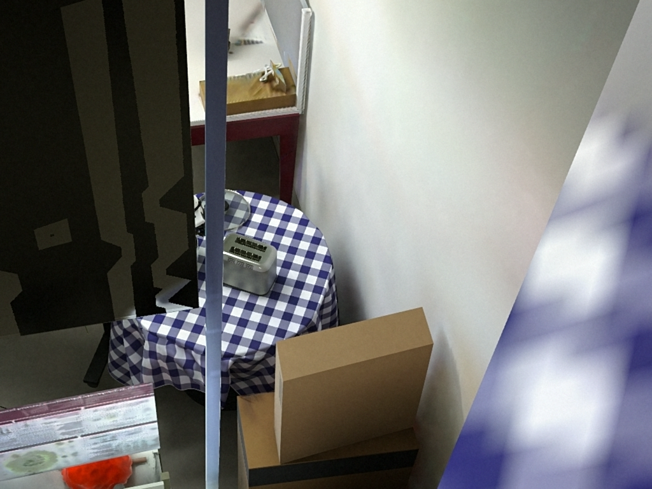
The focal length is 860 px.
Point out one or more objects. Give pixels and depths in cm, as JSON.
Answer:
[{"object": "silver toaster", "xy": [252, 255], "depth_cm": 346.4}]

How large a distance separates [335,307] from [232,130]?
112.4 centimetres

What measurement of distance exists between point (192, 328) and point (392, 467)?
3.122 feet

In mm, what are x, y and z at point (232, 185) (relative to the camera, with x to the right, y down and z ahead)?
(-552, -348, 5062)

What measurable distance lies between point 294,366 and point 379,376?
0.314 meters

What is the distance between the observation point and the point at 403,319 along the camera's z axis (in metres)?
2.835

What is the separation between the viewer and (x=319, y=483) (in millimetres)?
3214

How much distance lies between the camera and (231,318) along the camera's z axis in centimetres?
346.2

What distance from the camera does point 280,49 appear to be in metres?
4.566

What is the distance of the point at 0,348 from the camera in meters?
4.205

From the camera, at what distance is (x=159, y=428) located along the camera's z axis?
3.994m

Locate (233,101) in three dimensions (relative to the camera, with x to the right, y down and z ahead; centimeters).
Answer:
(-45.8, -70.6, 422.9)

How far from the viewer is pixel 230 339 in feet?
11.141

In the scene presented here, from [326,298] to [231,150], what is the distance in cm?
187.6

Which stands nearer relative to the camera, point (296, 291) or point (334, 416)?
point (334, 416)

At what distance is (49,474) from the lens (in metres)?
2.936
